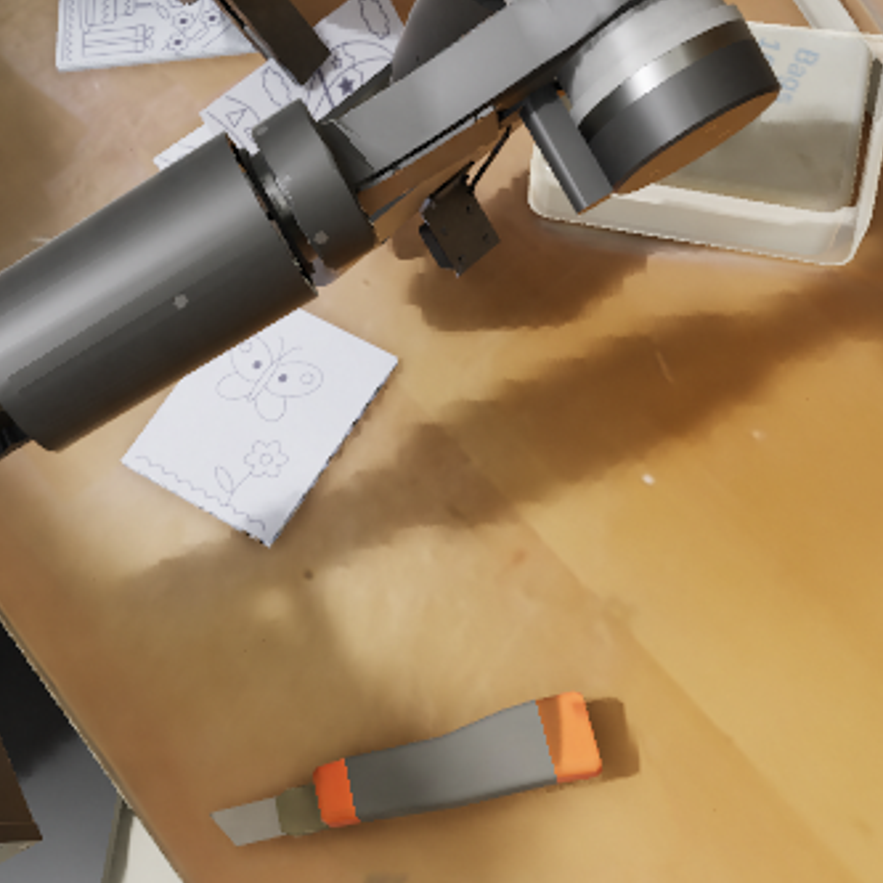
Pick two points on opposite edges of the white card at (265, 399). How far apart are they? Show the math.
Actual span ≈ 11.8 cm
Endpoints: (196, 500), (320, 321)
Span in the image = sqrt((320 - 196)^2 + (500 - 321)^2) = 218 px
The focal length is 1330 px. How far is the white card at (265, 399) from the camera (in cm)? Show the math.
Depth = focal length * actual span / span in the image = 1330 * 11.8 / 218 = 72.0 cm
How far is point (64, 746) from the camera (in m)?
1.468
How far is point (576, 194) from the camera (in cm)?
40.6
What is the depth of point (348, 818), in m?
0.591
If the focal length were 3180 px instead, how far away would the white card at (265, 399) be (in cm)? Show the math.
Depth = focal length * actual span / span in the image = 3180 * 11.8 / 218 = 172.1 cm
